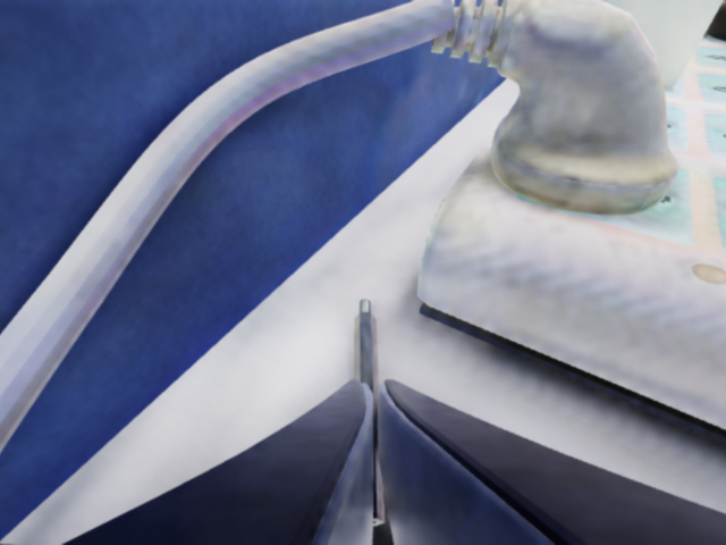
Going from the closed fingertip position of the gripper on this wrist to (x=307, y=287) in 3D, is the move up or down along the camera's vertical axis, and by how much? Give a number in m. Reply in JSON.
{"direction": "up", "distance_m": 0.025}

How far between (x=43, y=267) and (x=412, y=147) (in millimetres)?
132

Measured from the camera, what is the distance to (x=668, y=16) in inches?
4.69

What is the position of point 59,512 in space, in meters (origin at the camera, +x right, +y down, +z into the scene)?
(-0.055, 0.044, 0.067)

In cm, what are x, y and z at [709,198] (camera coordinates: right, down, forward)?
(7.2, -1.5, 8.3)

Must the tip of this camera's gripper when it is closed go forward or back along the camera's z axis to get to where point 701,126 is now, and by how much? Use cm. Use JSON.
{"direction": "forward", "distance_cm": 3.0}

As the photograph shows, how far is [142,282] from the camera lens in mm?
70

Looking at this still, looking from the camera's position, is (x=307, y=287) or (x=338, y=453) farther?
(x=307, y=287)

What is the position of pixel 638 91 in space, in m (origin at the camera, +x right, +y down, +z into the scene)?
(0.050, -0.033, 0.073)

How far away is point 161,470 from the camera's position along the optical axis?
0.237 feet

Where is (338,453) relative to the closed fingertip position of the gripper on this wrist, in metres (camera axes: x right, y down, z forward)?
(-0.003, -0.011, -0.042)

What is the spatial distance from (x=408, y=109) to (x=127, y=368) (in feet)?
0.395

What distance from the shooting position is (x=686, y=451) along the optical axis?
0.079m

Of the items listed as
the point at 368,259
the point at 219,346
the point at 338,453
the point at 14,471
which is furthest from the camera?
the point at 368,259

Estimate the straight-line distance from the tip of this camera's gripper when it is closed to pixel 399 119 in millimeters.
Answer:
102

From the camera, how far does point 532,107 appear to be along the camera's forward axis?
7.9 cm

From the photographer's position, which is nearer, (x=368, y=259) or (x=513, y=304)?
(x=513, y=304)

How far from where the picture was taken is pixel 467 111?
0.659ft

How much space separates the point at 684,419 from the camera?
8.0cm

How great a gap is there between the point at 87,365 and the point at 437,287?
7.2 centimetres

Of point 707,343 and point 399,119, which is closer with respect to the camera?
point 707,343

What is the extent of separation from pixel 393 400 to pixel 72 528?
6.1cm

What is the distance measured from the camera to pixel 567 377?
0.090 metres

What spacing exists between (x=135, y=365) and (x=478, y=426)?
0.067 metres

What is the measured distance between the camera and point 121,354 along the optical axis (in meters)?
0.072

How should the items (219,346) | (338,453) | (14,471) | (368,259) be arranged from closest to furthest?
1. (338,453)
2. (14,471)
3. (219,346)
4. (368,259)

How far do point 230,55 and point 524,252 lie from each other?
0.066 meters
